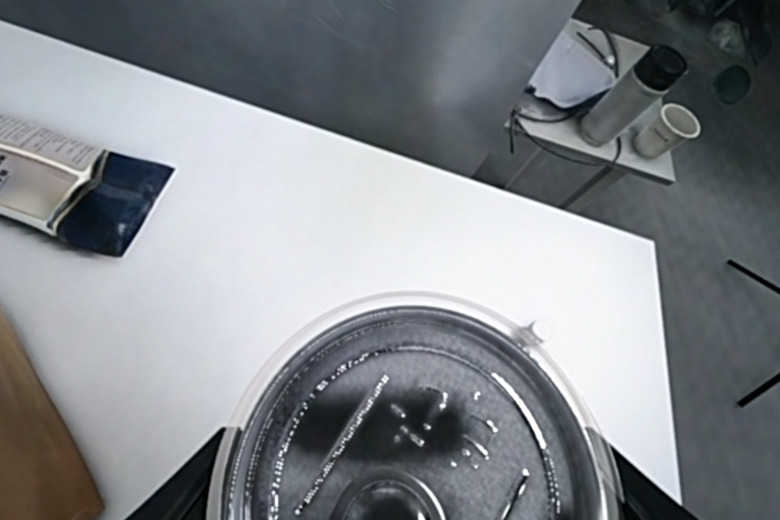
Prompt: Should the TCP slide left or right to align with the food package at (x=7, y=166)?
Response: left

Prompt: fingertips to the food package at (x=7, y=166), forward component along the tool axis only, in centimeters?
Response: 28.4

